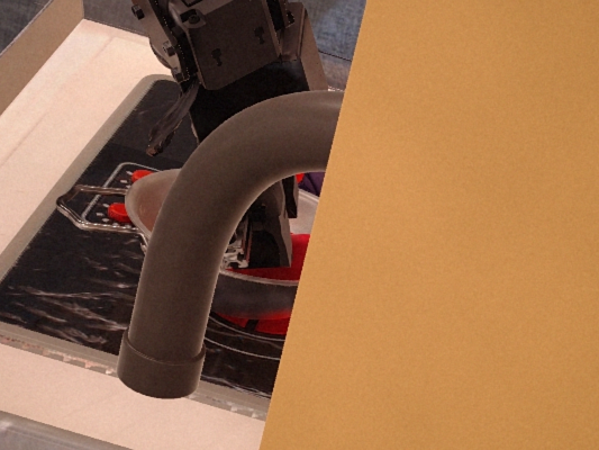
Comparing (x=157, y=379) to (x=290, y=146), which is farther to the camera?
(x=157, y=379)

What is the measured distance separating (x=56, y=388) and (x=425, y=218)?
0.408m

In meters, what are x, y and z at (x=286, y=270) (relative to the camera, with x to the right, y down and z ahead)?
(-0.005, 0.018, 0.934)

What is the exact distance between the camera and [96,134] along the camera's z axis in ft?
3.513

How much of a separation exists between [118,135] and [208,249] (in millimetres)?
359

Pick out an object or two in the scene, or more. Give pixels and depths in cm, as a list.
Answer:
- silver metal wok [152,197]: 97.0 cm
- tap spout [307,119]: 67.9 cm

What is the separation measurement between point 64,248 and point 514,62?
20.26 inches

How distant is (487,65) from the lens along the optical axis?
1.554 feet

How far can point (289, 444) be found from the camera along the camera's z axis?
517 mm

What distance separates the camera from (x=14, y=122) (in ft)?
3.520

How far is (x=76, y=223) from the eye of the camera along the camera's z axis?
0.924 meters

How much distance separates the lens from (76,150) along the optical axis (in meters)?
1.061

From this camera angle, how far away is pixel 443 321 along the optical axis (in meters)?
0.498

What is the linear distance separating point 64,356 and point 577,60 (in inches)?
17.91

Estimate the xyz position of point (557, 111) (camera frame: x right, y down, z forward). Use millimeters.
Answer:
(51, -22, 474)

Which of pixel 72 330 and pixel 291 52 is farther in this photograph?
pixel 72 330

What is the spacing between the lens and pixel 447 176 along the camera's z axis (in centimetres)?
48.5

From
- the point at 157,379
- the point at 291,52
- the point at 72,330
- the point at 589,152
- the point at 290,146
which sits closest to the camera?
the point at 589,152
